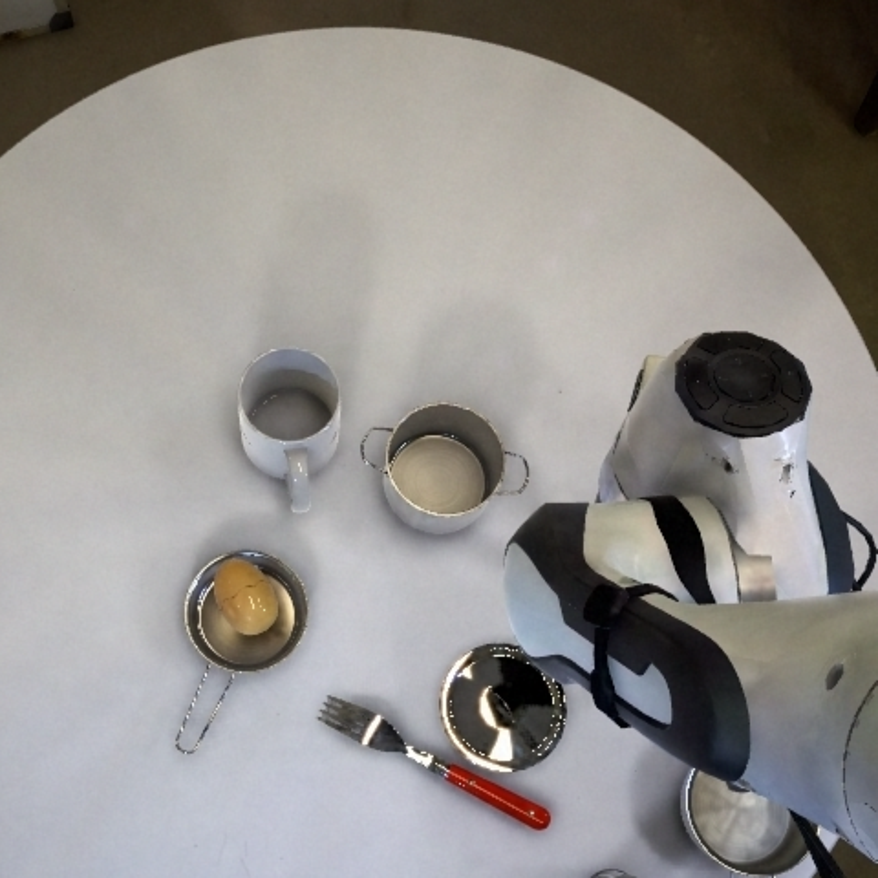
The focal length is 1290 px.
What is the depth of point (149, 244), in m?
1.153
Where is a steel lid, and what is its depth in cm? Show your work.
Position in the image: (529, 710)
Edges: (451, 665), (548, 753)
Span in pixels = √((548 - 451)² + (753 - 665)²) = 131 px
Physical span ≈ 10.0 cm
Depth = focal length · physical span / span in pixels = 1290 · 10.0 / 131 = 98.5 cm
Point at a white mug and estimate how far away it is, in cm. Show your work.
Position in the image: (300, 434)
Edges: (289, 346), (289, 499)
Span in pixels = 499 - 346 = 153 px
Physical span ≈ 13.0 cm
Depth = focal length · physical span / span in pixels = 1290 · 13.0 / 153 = 109.6 cm
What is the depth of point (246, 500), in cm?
107.8
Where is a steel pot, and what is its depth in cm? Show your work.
Position in the image: (419, 485)
Edges: (386, 496), (496, 431)
Span in pixels = √((496 - 386)² + (496 - 431)²) = 128 px
Physical span ≈ 10.5 cm
Depth = focal length · physical span / span in pixels = 1290 · 10.5 / 128 = 105.8 cm
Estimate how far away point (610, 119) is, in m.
1.190
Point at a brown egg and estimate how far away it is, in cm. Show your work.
Position in the image: (231, 582)
Edges: (214, 590), (255, 567)
Span in pixels = √((255 - 214)² + (590 - 567)²) = 47 px
Physical span ≈ 3.7 cm
Depth = focal length · physical span / span in pixels = 1290 · 3.7 / 47 = 101.6 cm
